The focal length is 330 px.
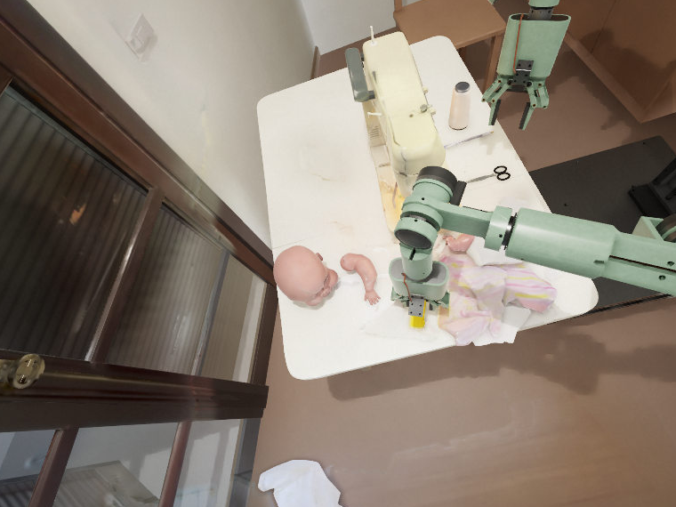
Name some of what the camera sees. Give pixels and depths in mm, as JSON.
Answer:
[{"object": "pinkish-white cylinder", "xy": [460, 105], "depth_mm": 870}, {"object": "cream sewing machine", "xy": [401, 88], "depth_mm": 658}, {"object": "pink striped fabric", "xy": [462, 320], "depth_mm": 707}]

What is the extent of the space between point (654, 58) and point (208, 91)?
72.67 inches

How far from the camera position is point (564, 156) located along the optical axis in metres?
1.65

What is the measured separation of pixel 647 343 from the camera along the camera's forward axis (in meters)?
1.25

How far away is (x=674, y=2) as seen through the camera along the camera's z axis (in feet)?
4.25

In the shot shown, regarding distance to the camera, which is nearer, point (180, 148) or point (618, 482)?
point (180, 148)

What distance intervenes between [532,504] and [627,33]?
2.01 metres

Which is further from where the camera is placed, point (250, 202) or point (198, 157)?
point (250, 202)

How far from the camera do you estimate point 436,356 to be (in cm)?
140.3

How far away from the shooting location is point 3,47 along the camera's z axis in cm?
57.0

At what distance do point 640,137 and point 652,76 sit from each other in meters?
0.27

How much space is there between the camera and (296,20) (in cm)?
199.1

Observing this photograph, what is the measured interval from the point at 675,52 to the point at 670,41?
50 millimetres

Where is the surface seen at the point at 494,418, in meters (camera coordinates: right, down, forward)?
(0.590, 0.623, 1.266)

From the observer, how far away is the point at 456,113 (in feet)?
2.94

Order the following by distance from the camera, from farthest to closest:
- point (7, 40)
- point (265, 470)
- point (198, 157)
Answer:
point (265, 470)
point (198, 157)
point (7, 40)

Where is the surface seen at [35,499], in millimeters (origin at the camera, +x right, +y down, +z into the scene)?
(-563, 457, 620)

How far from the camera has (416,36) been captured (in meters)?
1.58
